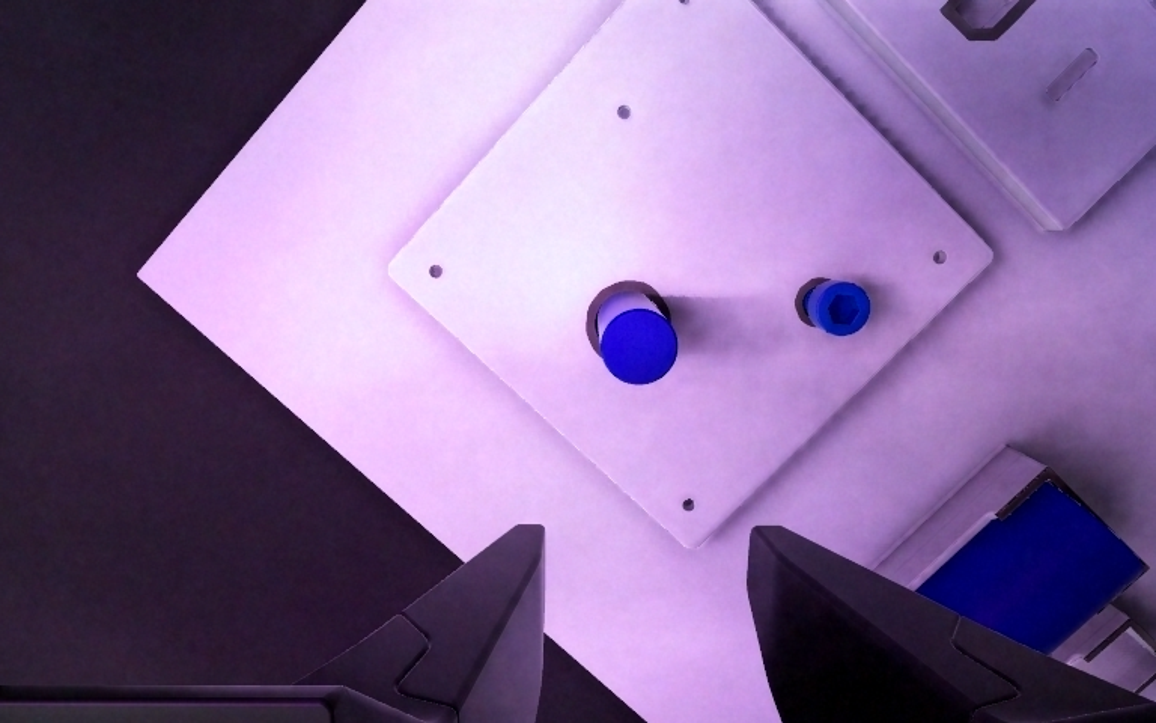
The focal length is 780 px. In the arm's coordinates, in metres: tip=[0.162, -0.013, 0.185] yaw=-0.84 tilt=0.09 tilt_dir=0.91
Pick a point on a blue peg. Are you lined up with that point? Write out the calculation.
Blue peg: at (638, 324)
Where the gripper would land: (617, 410)
Gap right in the picture ~ 0.003 m
Gap up in the picture ~ 0.027 m
Picture right, in the arm's axes = (cos(yaw), sin(yaw)) = (cos(-0.84), sin(-0.84)) = (0.667, -0.745)
Picture up, in the arm's axes = (-sin(yaw), cos(yaw)) = (0.745, 0.667)
Move = gap right * picture right + gap up * picture up = 0.003 * (0.667, -0.745) + 0.027 * (0.745, 0.667) = (0.022, 0.016) m
Target = tip + move = (0.162, -0.013) + (0.022, 0.016) = (0.184, 0.003) m
Distance to move = sqrt(0.022**2 + 0.016**2) = 0.027 m
Lined up (within 0.02 m)? 0.027 >= 0.02, so no
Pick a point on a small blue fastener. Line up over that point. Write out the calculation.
Small blue fastener: at (830, 305)
Where the gripper would land: (617, 410)
Gap right in the picture ~ 0.049 m
Gap up in the picture ~ 0.030 m
Picture right, in the arm's axes = (cos(yaw), sin(yaw)) = (cos(-0.84), sin(-0.84)) = (0.667, -0.745)
Picture up, in the arm's axes = (-sin(yaw), cos(yaw)) = (0.745, 0.667)
Move = gap right * picture right + gap up * picture up = 0.049 * (0.667, -0.745) + 0.030 * (0.745, 0.667) = (0.055, -0.016) m
Target = tip + move = (0.162, -0.013) + (0.055, -0.016) = (0.217, -0.029) m
Distance to move = sqrt(0.055**2 + (-0.016)**2) = 0.057 m
Lined up to begin with (within 0.02 m)? 0.057 >= 0.02, so no
